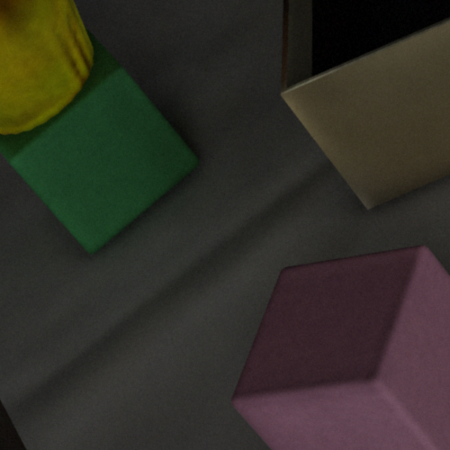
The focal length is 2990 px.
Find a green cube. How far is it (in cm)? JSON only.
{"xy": [85, 189], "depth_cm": 121.9}
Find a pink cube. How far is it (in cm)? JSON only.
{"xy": [346, 392], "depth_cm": 99.6}
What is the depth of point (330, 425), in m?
1.014
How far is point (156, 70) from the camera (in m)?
1.304
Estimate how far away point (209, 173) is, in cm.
123.2
